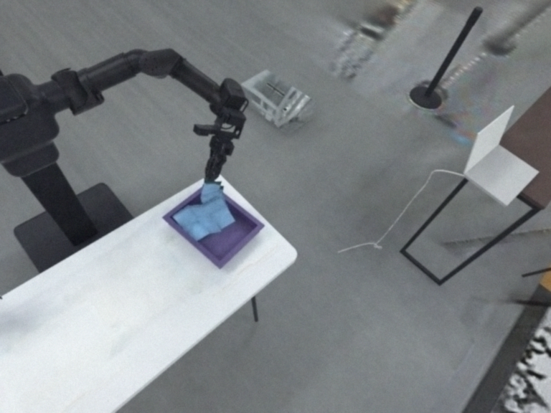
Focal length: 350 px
Out of point (x=364, y=355) and the blue garment at (x=206, y=223), the one further from the camera is point (x=364, y=355).
Of point (x=56, y=194) and point (x=160, y=179), the shallower in depth is point (x=56, y=194).
Relative to the camera, point (x=297, y=335) sits at a depth of 207 cm.
